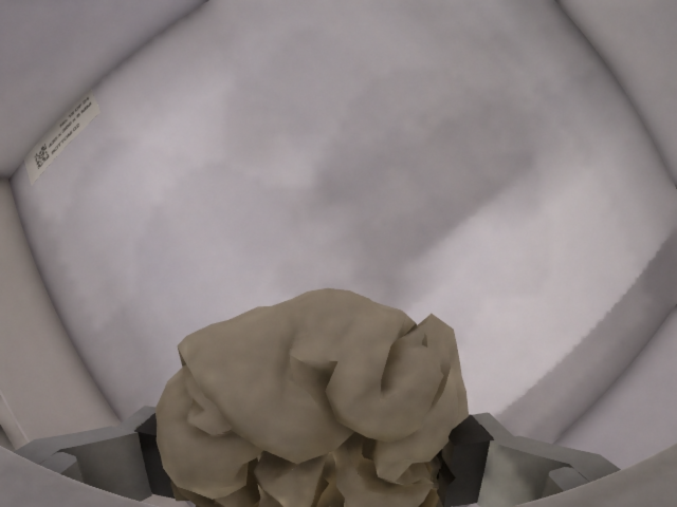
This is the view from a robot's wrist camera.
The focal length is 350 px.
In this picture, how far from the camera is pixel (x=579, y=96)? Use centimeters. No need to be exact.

17 cm

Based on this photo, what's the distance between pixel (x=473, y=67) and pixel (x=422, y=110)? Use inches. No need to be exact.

2 in

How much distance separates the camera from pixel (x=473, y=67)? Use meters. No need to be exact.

0.17 m

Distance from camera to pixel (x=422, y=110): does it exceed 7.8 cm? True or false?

true

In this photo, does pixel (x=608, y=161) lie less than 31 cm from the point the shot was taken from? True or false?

true

